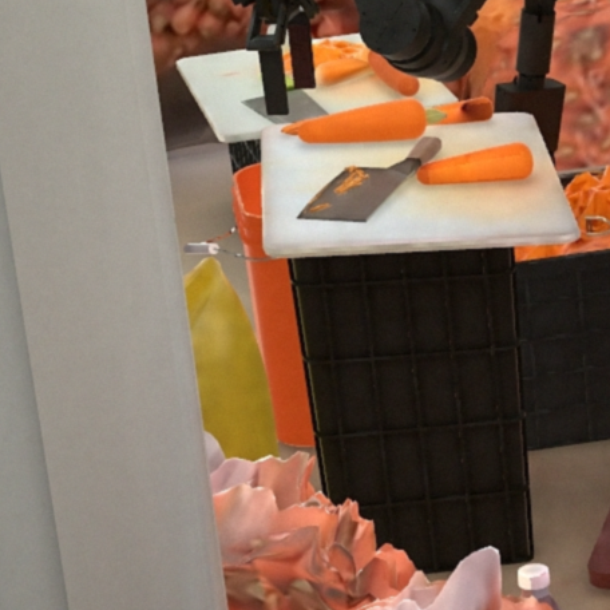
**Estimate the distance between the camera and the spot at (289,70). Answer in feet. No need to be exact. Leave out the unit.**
14

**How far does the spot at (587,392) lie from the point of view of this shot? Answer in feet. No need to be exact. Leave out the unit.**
12

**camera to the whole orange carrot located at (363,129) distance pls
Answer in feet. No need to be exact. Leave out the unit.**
11

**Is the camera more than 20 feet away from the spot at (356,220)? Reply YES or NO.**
NO

